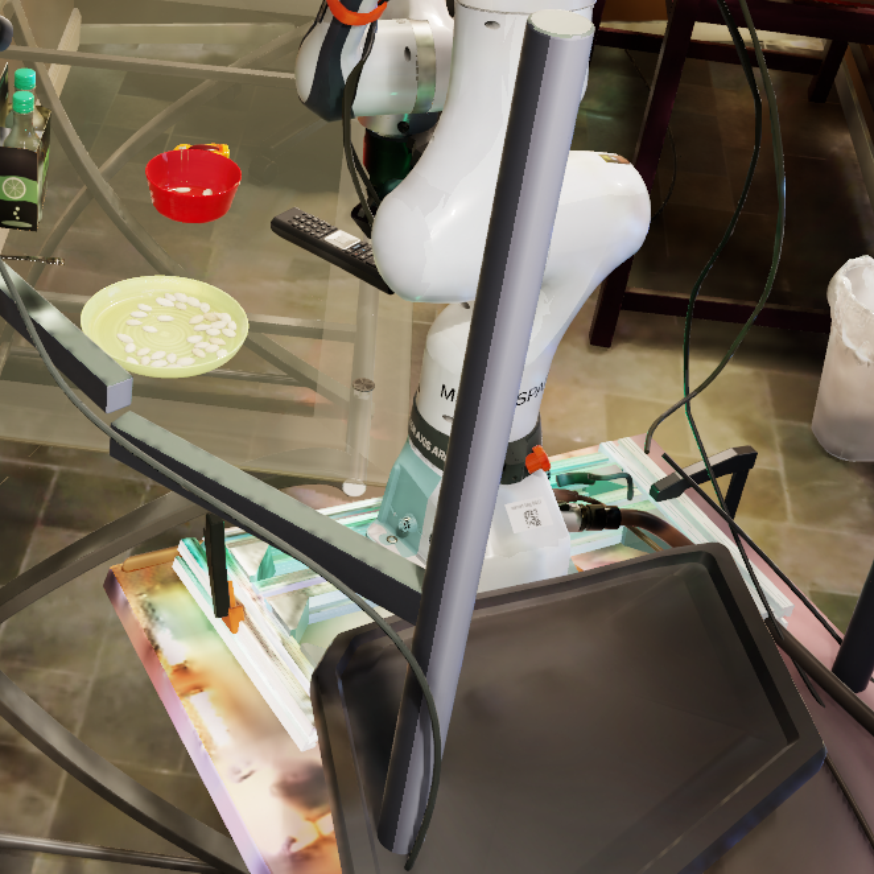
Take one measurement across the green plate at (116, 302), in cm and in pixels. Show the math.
Real span ≈ 18.5 cm
Edge pixels: (81, 326), (247, 326)
Span in the image = 247 - 81 = 166 px
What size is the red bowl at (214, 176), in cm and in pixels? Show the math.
Real span ≈ 10.9 cm
Edge pixels: (149, 186), (238, 186)
Span in the image = 238 - 149 = 89 px
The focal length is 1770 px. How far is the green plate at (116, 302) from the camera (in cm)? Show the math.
Distance from the camera = focal length * real span / span in the image = 1770 * 18.5 / 166 = 197.3 cm
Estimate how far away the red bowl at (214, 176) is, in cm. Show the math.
Distance from the camera = focal length * real span / span in the image = 1770 * 10.9 / 89 = 216.8 cm
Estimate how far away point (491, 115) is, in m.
1.420
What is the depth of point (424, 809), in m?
1.198
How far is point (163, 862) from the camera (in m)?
2.244
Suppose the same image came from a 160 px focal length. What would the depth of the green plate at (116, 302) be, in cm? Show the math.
Distance from the camera = focal length * real span / span in the image = 160 * 18.5 / 166 = 17.8 cm
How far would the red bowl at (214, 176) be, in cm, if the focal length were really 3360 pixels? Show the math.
Distance from the camera = focal length * real span / span in the image = 3360 * 10.9 / 89 = 411.5 cm
